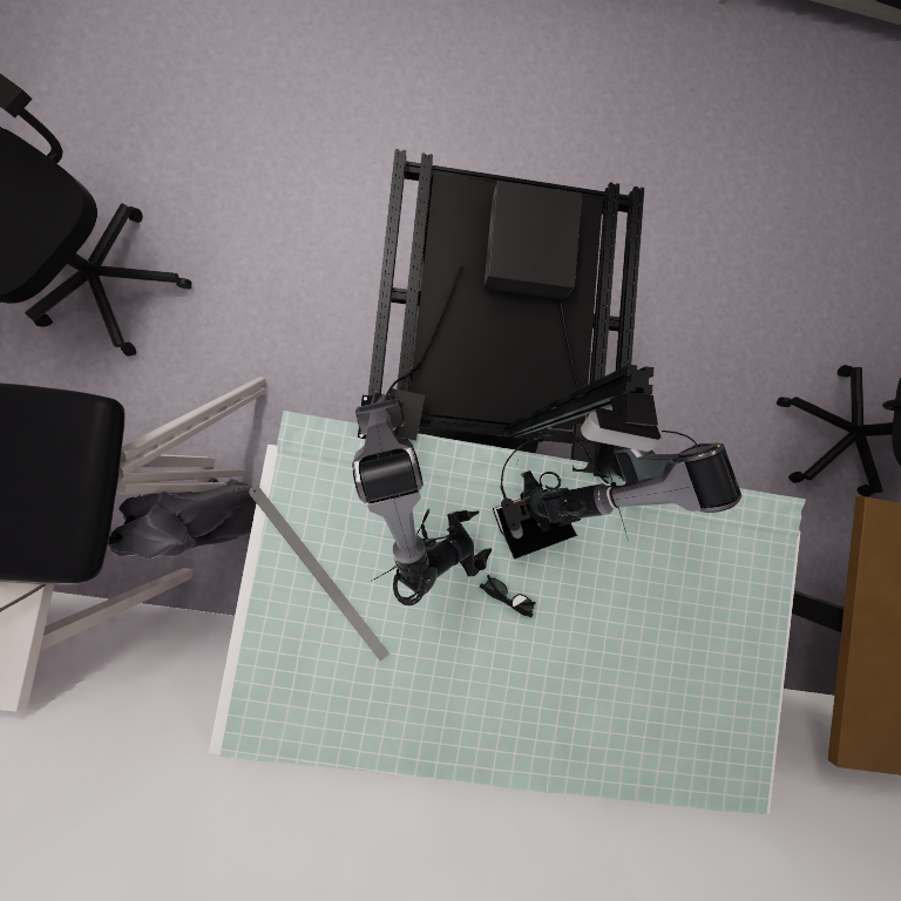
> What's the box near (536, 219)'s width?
236mm
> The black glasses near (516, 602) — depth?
961mm
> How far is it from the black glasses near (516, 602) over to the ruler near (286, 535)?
596mm
